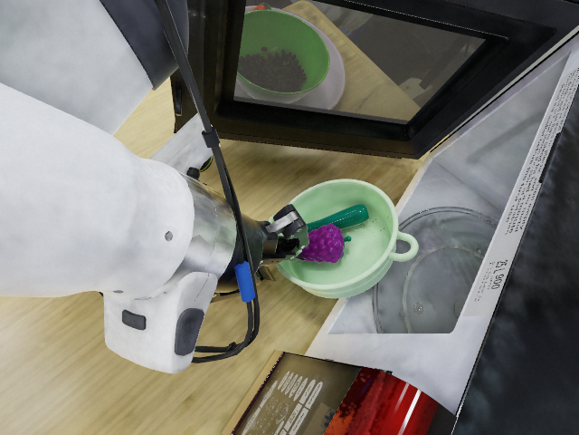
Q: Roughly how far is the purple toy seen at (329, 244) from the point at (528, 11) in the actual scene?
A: Roughly 285 millimetres.
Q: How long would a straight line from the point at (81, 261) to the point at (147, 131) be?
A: Roughly 379 millimetres.
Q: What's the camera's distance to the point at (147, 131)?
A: Roughly 472 millimetres.
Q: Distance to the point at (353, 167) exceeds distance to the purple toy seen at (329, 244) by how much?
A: Roughly 138 millimetres.
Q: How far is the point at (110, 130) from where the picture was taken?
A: Roughly 207 millimetres.
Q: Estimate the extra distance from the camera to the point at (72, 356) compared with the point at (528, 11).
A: Roughly 75 millimetres.
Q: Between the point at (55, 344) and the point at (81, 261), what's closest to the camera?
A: The point at (81, 261).
